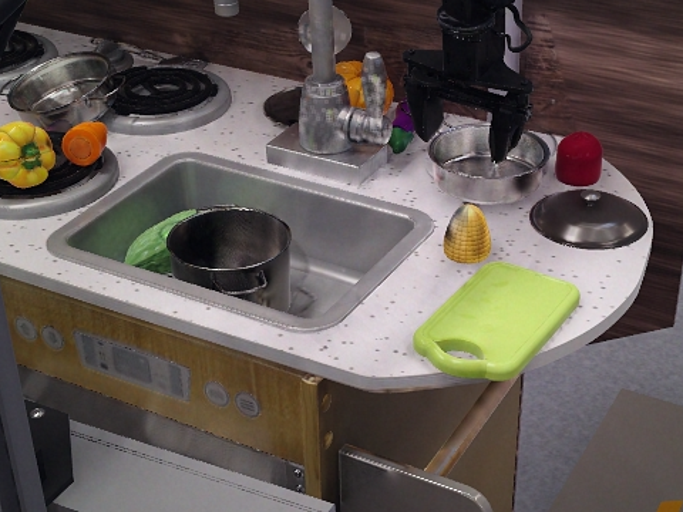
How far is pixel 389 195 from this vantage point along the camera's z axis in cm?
104.4

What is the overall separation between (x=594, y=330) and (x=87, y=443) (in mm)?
357

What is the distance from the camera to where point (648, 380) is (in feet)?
5.685

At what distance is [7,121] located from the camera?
3.856 feet

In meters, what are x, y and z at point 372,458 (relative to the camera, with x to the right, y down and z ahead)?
(0.021, 0.142, 0.893)

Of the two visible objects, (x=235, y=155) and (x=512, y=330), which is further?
(x=235, y=155)

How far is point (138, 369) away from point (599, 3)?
18.94 inches

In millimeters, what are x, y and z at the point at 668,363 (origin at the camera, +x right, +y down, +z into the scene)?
(457, 150, 1765)

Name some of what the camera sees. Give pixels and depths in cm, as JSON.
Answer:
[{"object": "yellow corn", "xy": [467, 225], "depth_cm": 93.9}, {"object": "faucet handle", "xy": [377, 123], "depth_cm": 104.6}, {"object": "yellow toy food", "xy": [23, 135], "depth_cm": 100.2}, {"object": "green cutting board", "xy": [491, 327], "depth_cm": 86.1}, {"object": "metal lid", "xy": [594, 231], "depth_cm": 97.2}, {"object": "silver pan", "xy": [50, 83], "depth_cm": 119.6}]

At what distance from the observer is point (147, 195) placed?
1068 mm

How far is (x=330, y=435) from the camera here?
0.889 metres

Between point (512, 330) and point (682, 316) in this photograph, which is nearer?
point (512, 330)

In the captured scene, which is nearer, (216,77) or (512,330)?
(512,330)

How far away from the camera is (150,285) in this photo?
3.053 feet

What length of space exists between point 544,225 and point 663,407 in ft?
2.542

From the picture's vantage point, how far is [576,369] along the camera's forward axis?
175.8cm

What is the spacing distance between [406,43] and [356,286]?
32.9 centimetres

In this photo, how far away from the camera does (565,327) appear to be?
878mm
